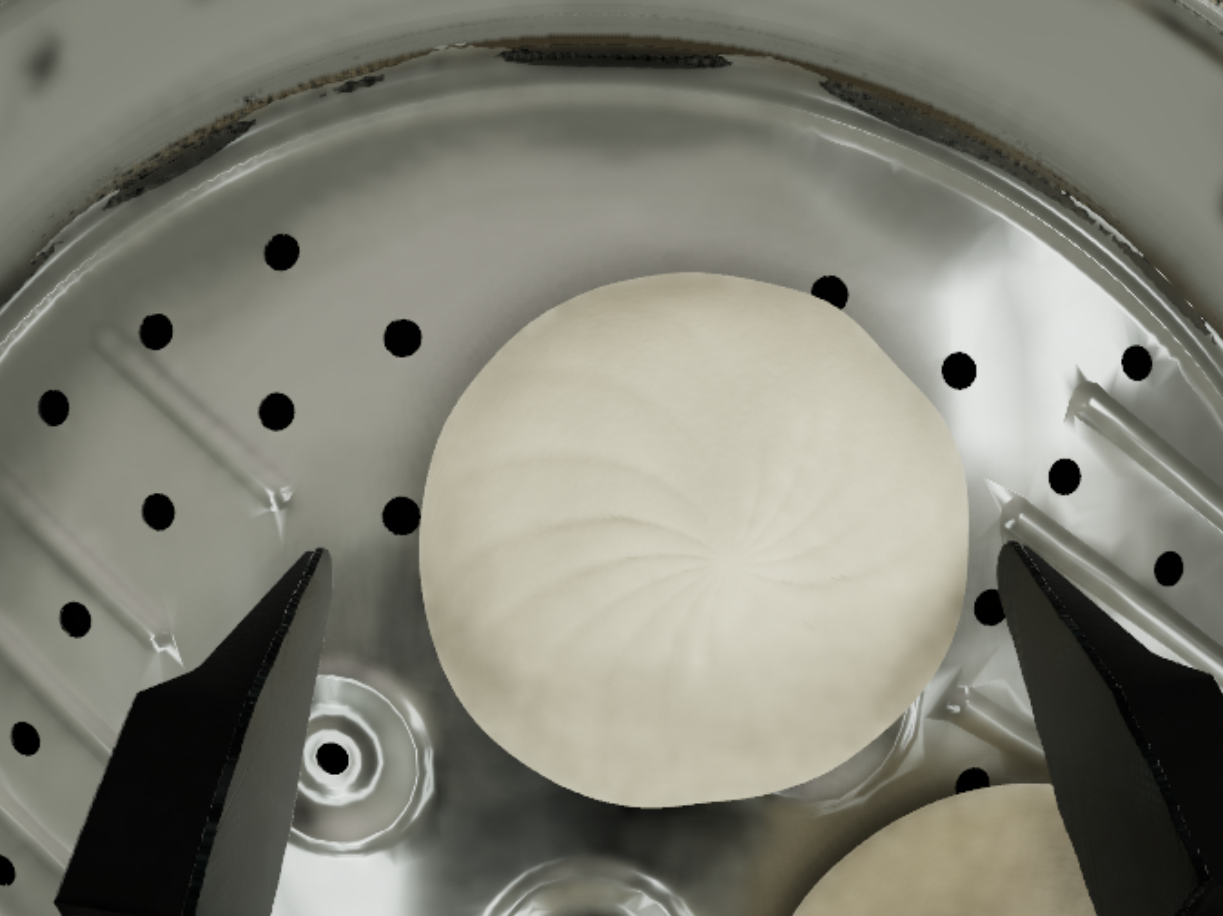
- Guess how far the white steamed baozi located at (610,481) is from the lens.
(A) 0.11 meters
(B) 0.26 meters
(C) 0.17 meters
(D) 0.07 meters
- A
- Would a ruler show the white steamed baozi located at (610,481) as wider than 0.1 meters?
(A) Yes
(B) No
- B
